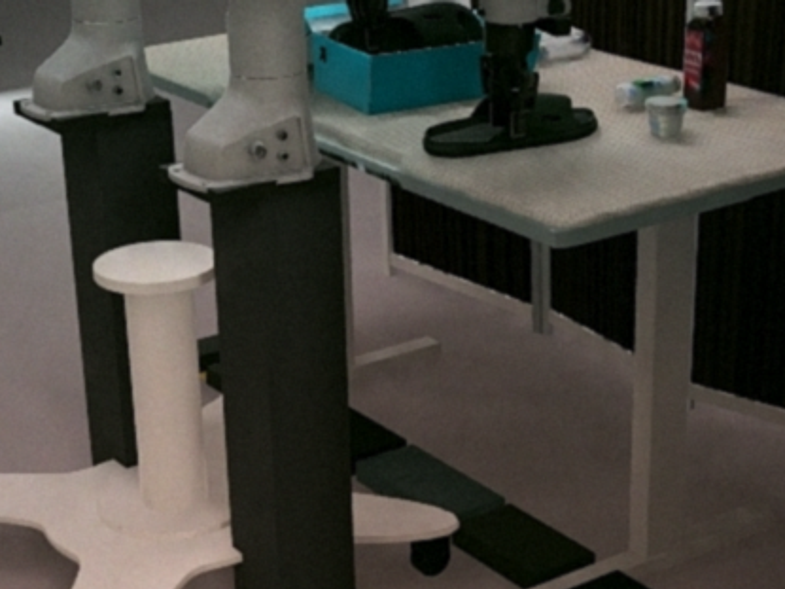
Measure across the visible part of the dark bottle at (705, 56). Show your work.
True span ≈ 14.8 cm
Opposite edges: (703, 111), (708, 17)
Apparent span = √((708 - 703)² + (111 - 17)²) = 94 px
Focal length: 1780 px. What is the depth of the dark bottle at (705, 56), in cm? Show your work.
Depth = focal length · true span / apparent span = 1780 · 14.8 / 94 = 280.3 cm
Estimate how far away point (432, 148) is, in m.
2.65
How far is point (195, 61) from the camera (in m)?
3.28
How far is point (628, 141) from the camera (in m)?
2.71
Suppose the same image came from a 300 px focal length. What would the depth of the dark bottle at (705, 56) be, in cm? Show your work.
Depth = focal length · true span / apparent span = 300 · 14.8 / 94 = 47.2 cm
